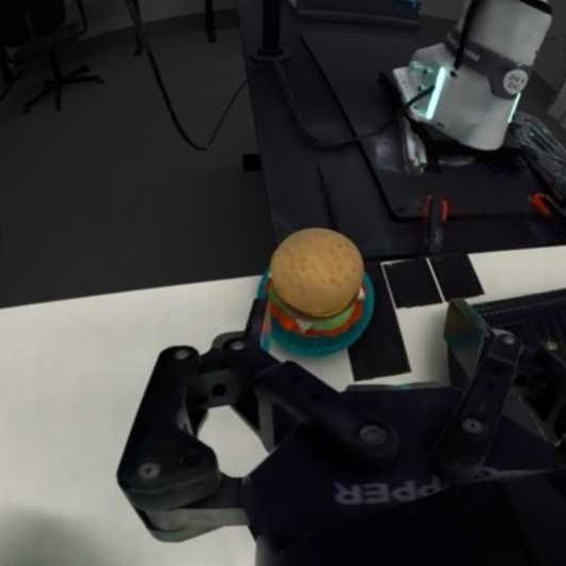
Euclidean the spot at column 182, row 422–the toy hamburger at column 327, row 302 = 15.4 centimeters
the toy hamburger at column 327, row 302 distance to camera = 22.8 centimeters
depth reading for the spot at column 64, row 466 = 21.4 centimeters
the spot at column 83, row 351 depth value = 26.4 centimeters
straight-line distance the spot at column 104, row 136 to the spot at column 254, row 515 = 201.8 centimeters
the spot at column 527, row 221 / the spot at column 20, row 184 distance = 207.5 centimeters
